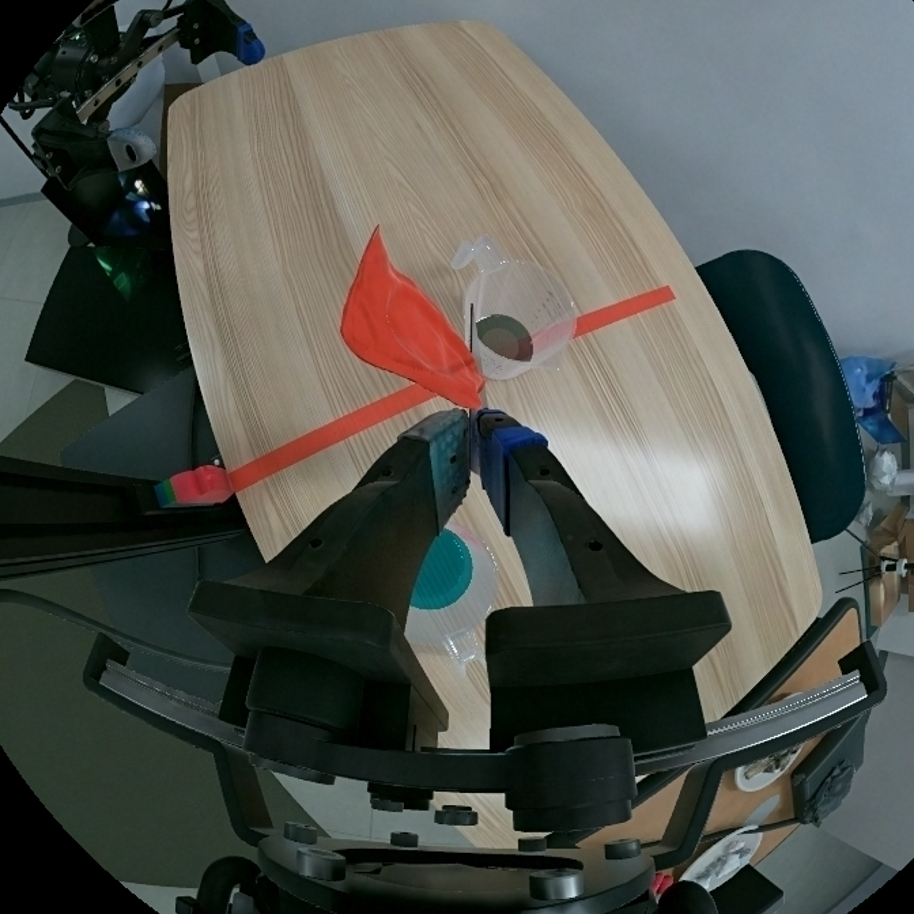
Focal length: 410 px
- Compute the distance between the fingertips and the clear measuring cup at pixel (517,297).
- 27.5 centimeters, roughly.
